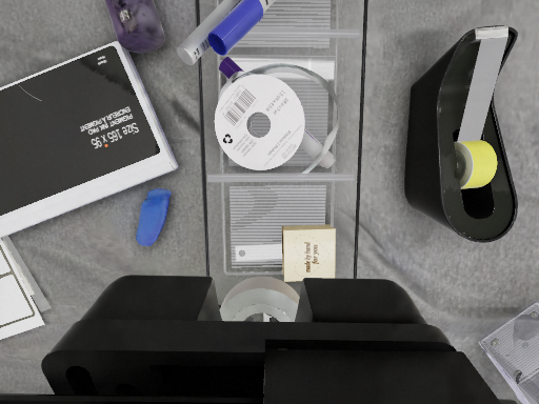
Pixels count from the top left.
### Tell me how much farther the gripper must advance to line up with the black tape dispenser near 459,110. Measure in millimeters.
116

### Distance and direction, both horizontal and vertical, from the gripper's aim to the black tape dispenser near 459,110? Measure in millimeters. Positive means right and up.
164, 111

### How far across, left or right, is the cream block near 303,254 from the jaws? Measure in millimeters. Use signs: + is right.
37

### How do I reposition the tool tip sideways and up or down so it's aimed at the tape roll near 475,174? Measure in millimeters. Count right and up as positive.
167, 66

### How far ahead, along the approach direction, is the cream block near 303,254 from the gripper fingers? Measure in millimeters.
91

